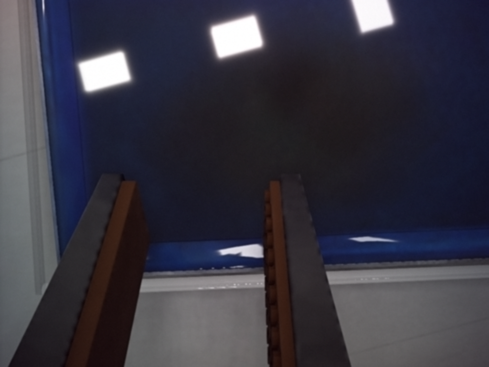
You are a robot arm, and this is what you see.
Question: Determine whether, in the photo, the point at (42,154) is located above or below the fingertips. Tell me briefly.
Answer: In the photo, the point at (42,154) is above the fingertips.

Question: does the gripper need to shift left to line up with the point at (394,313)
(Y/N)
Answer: N.

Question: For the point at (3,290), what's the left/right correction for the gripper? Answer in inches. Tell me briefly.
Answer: Should be 2.7 inches to the left.

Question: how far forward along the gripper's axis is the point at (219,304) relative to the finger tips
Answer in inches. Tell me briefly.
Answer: Something like 0.3 inches.

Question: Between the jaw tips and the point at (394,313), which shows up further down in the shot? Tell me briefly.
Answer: In the shot, the point at (394,313) appears further down.

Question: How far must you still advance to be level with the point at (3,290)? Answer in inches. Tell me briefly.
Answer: Looks like 0.5 inches.

